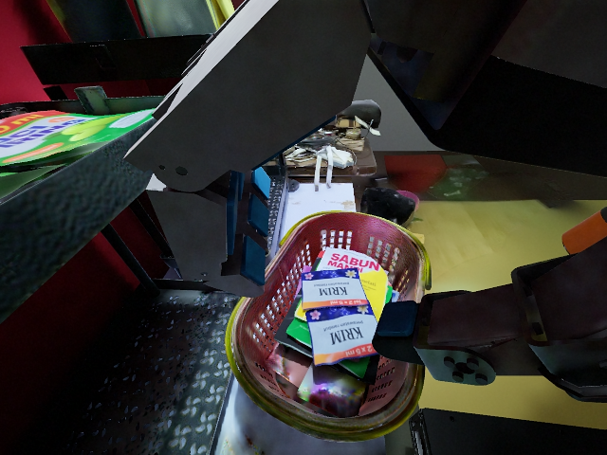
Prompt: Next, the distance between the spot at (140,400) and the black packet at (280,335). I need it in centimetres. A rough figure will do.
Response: 21

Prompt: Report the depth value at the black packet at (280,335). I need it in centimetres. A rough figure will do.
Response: 29

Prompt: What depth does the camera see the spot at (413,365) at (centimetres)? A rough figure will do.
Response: 21

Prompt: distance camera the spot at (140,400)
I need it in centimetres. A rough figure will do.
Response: 31

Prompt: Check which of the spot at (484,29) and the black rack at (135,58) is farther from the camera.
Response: black rack at (135,58)

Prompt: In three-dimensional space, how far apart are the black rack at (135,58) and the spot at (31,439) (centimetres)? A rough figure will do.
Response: 43

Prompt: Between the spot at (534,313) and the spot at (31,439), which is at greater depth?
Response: spot at (31,439)

